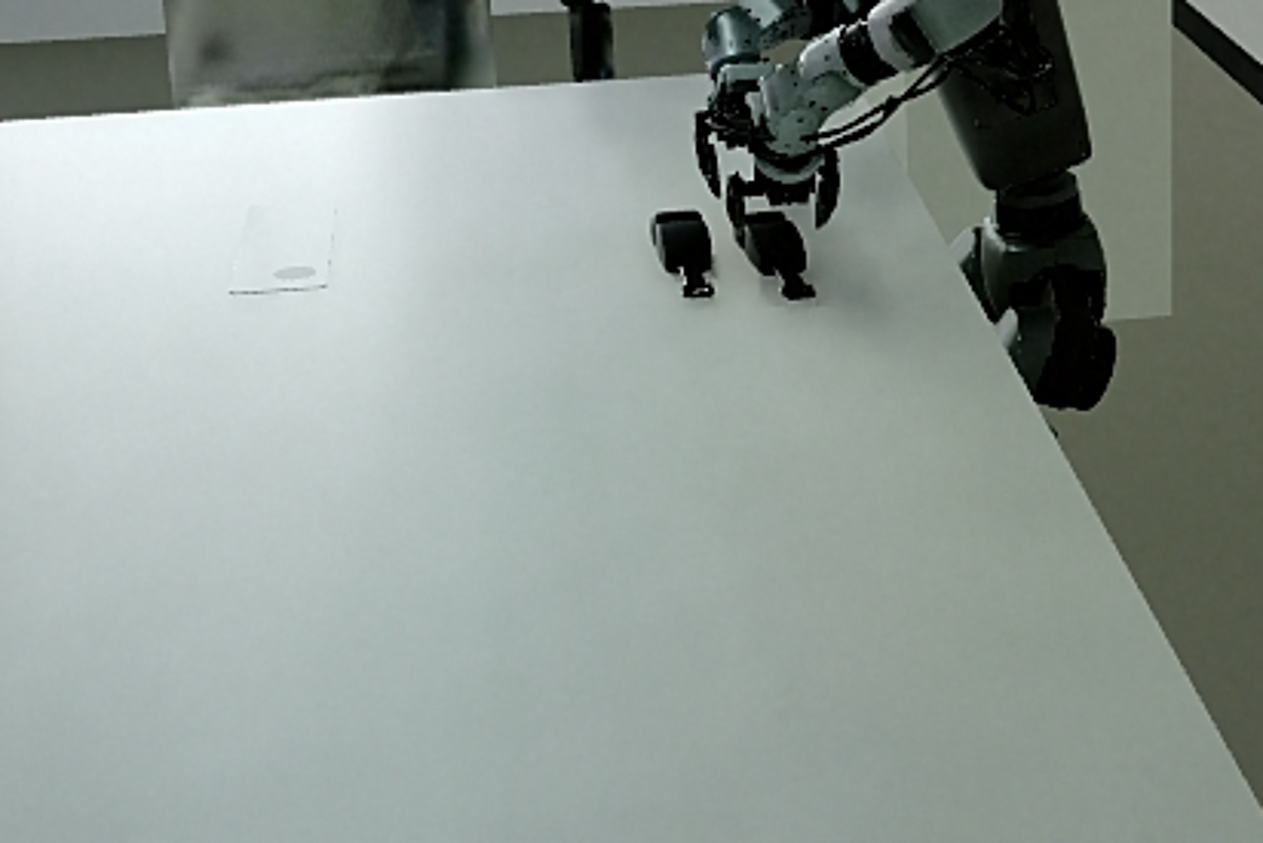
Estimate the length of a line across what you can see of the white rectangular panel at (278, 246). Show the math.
Real span ≈ 9.2 cm
Opposite edges: (239, 246), (330, 246)
Span in pixels = 330 − 239 = 91 px
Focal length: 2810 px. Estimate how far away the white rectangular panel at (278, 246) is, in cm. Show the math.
Depth = focal length × real span / span in pixels = 2810 × 9.2 / 91 = 284.1 cm
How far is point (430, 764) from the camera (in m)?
1.741
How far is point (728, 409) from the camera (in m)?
2.326
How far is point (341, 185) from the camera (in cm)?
299.3
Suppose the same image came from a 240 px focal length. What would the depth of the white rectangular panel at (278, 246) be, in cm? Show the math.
Depth = focal length × real span / span in pixels = 240 × 9.2 / 91 = 24.3 cm
